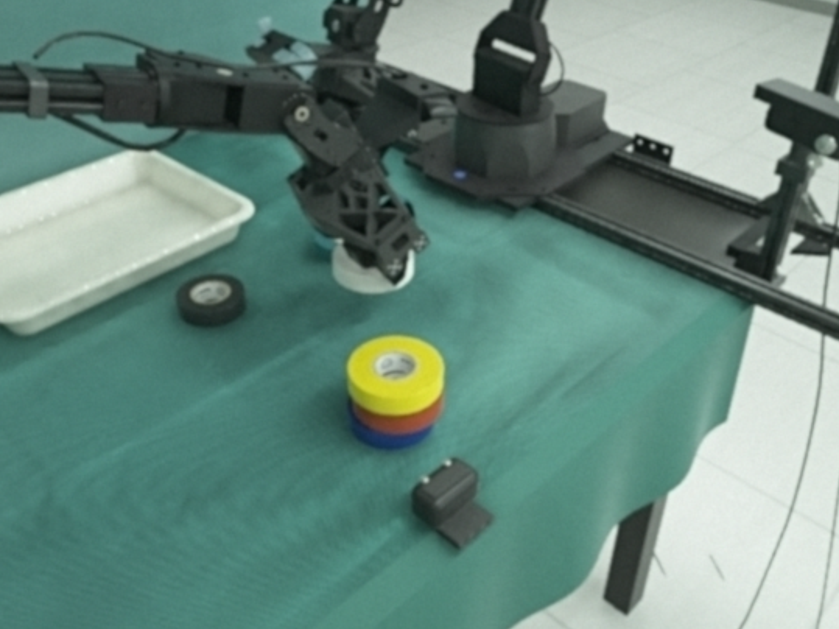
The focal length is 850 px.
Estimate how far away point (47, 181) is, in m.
0.974
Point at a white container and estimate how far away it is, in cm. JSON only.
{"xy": [19, 245], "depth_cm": 92.8}
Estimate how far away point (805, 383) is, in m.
1.922
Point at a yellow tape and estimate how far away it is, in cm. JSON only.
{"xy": [410, 357], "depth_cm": 69.9}
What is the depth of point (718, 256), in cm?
96.6
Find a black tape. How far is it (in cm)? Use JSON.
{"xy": [186, 305], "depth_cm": 81.8}
